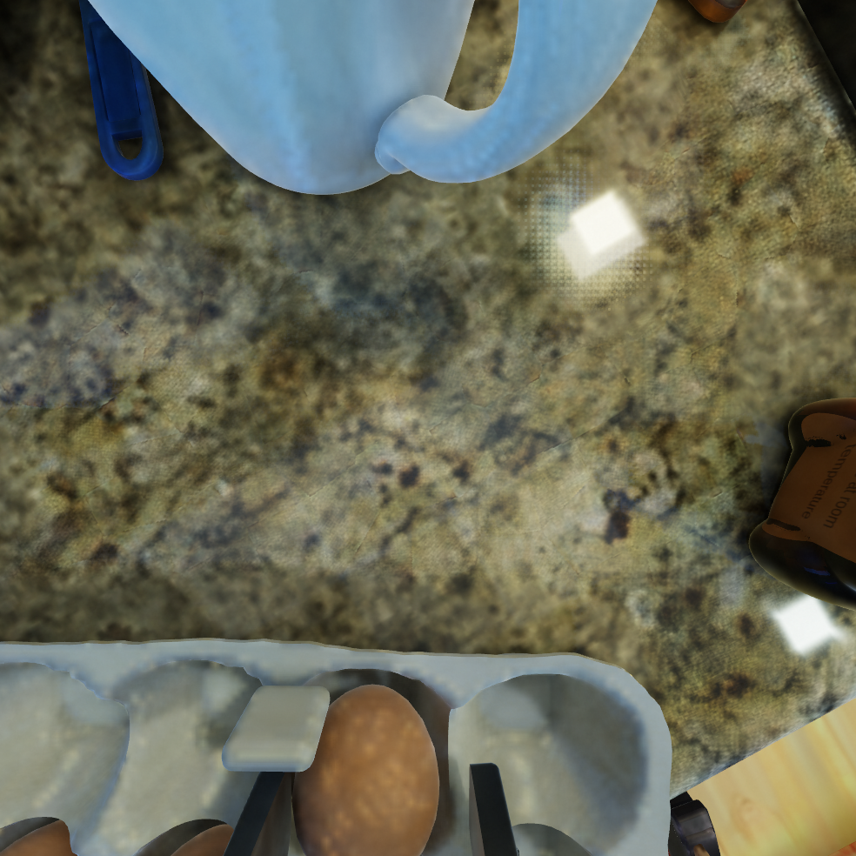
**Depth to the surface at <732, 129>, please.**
14 cm

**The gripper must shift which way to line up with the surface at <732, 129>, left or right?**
right

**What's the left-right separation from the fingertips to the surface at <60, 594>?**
11 cm to the left

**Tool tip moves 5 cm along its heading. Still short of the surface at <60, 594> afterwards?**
no

